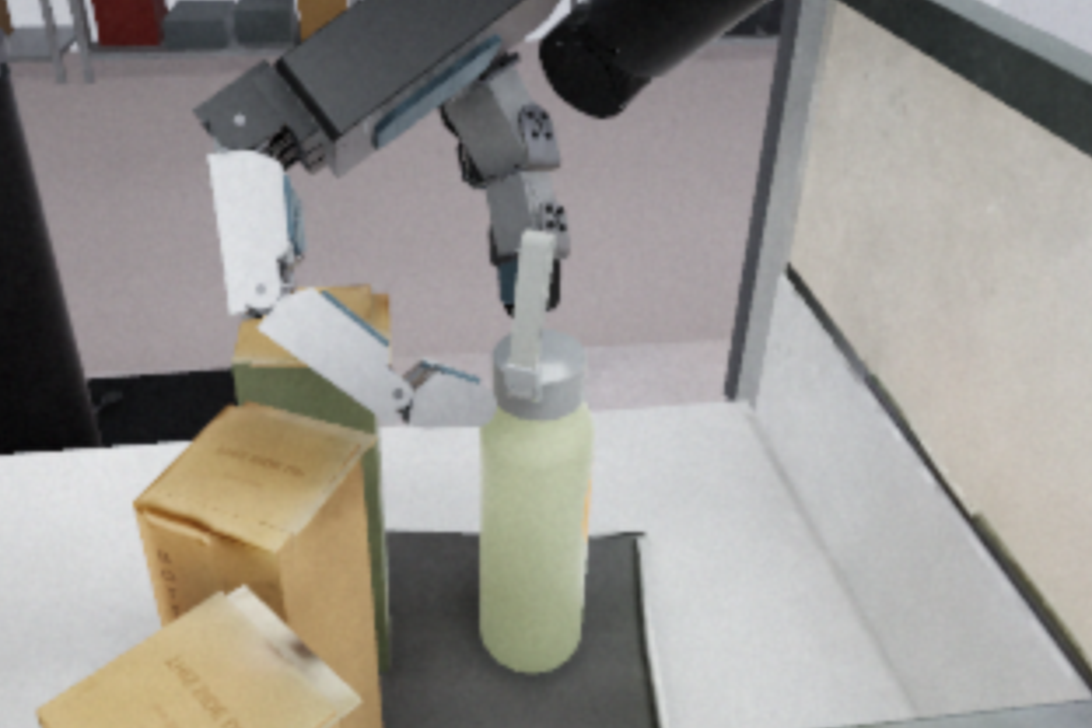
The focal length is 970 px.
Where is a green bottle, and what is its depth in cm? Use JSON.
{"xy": [547, 593], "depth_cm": 50.6}
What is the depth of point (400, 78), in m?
0.333
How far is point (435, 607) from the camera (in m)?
0.579
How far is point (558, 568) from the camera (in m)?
0.499
